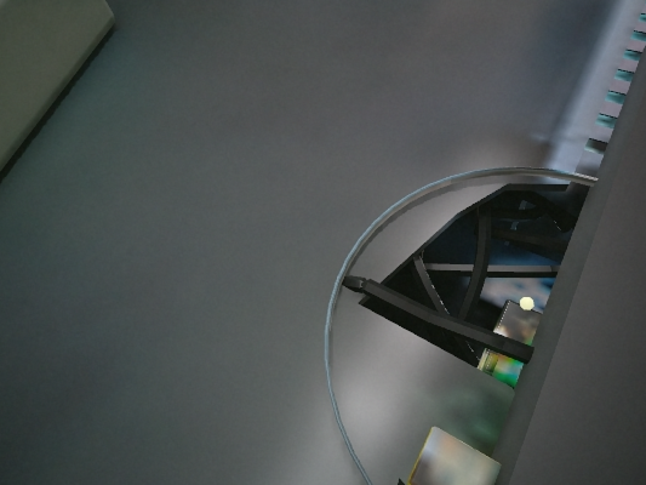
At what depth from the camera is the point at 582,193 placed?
0.112 m

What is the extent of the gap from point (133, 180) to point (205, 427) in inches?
3.14

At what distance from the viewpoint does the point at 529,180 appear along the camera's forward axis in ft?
0.354

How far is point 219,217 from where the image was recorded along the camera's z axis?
4.62 inches

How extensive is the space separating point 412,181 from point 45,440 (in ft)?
0.347

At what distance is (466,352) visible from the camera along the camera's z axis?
9.3cm

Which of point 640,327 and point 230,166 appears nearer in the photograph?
point 640,327

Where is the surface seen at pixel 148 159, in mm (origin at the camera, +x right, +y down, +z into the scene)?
(-56, -27, 135)

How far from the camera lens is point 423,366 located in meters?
0.087

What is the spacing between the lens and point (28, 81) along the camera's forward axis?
0.477ft

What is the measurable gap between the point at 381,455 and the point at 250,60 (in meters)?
0.139

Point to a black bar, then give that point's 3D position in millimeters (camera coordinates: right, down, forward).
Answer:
[502, 347], at (37, 22, 83)

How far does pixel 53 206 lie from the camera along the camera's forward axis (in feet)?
0.425

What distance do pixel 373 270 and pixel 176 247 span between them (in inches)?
2.13

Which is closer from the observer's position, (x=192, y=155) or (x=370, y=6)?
(x=192, y=155)

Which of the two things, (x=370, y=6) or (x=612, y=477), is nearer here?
(x=612, y=477)

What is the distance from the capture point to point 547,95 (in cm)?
12.3

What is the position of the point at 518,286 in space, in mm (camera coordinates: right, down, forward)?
(67, 15, 138)
